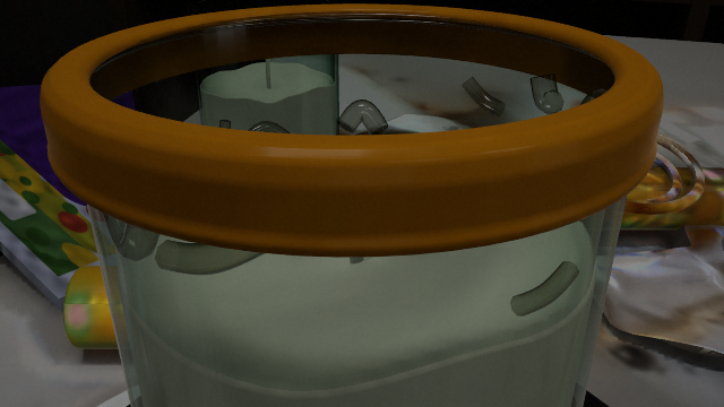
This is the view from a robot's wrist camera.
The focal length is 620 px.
Going straight from pixel <89, 45> to the gold ring located at <197, 163> covers 4.2cm.
The distance between the lens and pixel <710, 323> is 30.0cm.
From the lens, the translucent ring located at <656, 204> is about 32.4cm away.
By my estimate, pixel <75, 207> is 36.1cm from the camera.
The gold ring located at <197, 163> lies at roughly 5.0cm from the camera.
The camera depth at pixel <655, 261> is 34.2cm.
